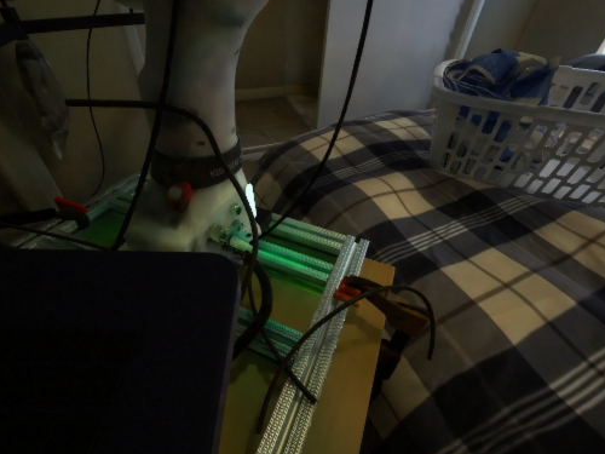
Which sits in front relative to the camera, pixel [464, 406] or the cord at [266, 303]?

cord at [266, 303]

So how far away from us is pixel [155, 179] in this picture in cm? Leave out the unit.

35.9

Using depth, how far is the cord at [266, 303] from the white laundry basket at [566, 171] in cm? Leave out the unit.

109.6

